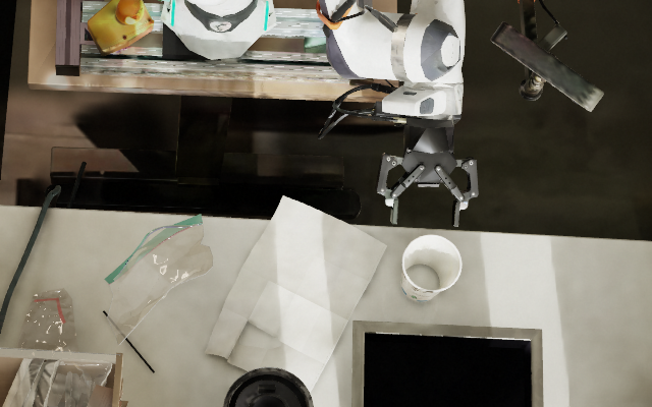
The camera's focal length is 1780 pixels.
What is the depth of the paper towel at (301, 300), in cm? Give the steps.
True span ≈ 17.8 cm
Endpoints: (240, 270), (346, 323)
Span in the image = √((346 − 240)² + (323 − 270)²) = 119 px
Distance from the camera = focal length × true span ÷ span in the image = 1780 × 17.8 ÷ 119 = 266.3 cm
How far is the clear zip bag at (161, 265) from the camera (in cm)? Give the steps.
True span ≈ 18.1 cm
Endpoints: (109, 309), (203, 231)
Span in the image = √((203 − 109)² + (309 − 231)²) = 122 px
Distance from the camera = focal length × true span ÷ span in the image = 1780 × 18.1 ÷ 122 = 264.1 cm
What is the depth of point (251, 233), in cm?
270.8
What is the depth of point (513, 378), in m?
2.809
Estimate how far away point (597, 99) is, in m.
2.475
